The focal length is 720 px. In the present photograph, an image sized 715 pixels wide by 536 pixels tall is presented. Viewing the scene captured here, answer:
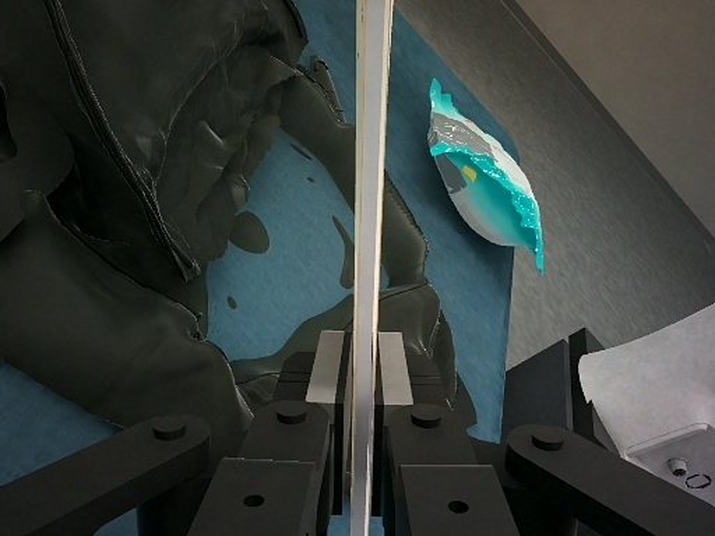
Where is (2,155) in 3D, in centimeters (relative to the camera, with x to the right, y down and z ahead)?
(-16.8, -5.3, 34.1)

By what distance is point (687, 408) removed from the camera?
64.8 centimetres

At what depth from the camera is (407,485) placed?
89 millimetres

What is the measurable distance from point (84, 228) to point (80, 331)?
6.4cm

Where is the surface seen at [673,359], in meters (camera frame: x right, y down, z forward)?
(0.291, 0.084, 0.666)

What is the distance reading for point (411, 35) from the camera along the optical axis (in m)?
0.999

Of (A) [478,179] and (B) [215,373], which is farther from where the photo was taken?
(A) [478,179]

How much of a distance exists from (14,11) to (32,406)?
0.219 meters

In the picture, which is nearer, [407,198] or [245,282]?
[245,282]

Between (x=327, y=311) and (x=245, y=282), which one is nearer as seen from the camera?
(x=245, y=282)

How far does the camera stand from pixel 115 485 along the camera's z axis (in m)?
0.096

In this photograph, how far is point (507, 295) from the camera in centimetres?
74.1

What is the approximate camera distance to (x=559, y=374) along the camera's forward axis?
0.747 m

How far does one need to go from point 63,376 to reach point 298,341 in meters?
0.164

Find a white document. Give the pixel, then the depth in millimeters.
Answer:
(373, 70), 99 millimeters

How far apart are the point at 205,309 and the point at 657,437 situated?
1.488ft

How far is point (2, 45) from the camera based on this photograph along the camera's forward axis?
376 millimetres

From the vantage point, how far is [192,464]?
10.6 centimetres
